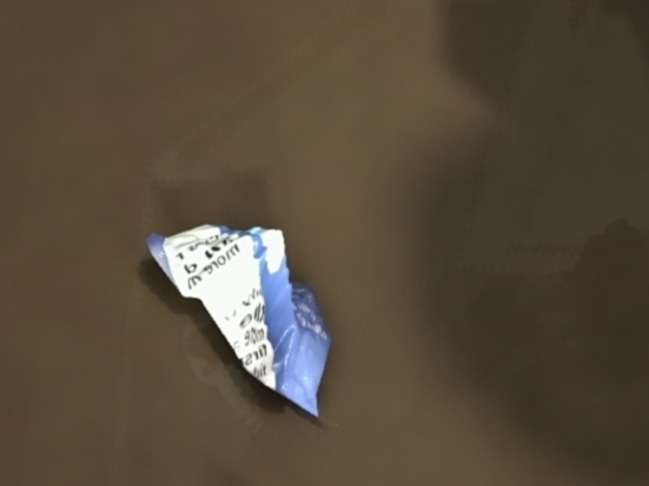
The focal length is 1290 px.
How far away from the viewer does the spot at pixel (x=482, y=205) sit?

~37.6 centimetres

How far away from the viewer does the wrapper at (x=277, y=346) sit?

~34.1 centimetres

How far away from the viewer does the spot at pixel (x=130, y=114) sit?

~38.5 centimetres

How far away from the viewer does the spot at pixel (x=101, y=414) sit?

~34.7 centimetres

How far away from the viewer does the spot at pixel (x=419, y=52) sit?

~39.7 centimetres

